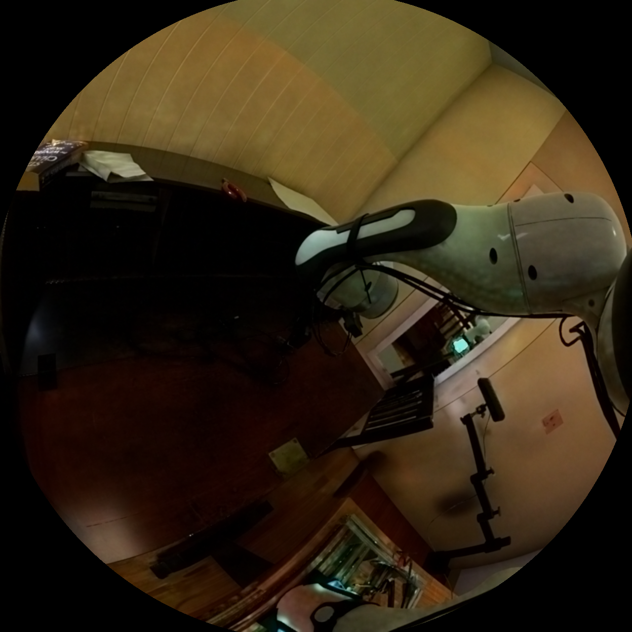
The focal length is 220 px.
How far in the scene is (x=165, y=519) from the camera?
0.184m

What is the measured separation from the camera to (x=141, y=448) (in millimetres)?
240

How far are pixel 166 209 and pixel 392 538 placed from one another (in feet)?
6.970

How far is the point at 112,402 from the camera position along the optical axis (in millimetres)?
249

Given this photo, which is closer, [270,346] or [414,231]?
[414,231]

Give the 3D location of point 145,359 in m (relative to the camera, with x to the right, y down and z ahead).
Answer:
(-0.327, 0.084, 0.338)

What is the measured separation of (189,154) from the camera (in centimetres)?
49.0

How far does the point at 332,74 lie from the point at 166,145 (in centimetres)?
60.2

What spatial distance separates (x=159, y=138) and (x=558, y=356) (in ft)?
5.792

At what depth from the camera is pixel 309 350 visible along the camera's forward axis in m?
0.653

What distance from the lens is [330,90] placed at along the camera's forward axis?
1.677 feet

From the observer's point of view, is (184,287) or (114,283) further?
(184,287)

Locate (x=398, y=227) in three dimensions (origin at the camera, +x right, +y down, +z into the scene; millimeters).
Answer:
(78, -84, 191)

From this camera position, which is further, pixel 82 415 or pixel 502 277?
pixel 82 415

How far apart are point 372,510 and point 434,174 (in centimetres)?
212.6

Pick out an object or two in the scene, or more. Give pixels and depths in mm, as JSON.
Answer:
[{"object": "chair", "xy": [417, 426], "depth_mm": 657}, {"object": "black cable", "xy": [211, 359], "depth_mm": 429}, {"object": "paper sheet", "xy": [301, 206], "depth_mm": 704}]

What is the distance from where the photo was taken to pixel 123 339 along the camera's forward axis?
327 millimetres

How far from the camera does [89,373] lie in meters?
0.241
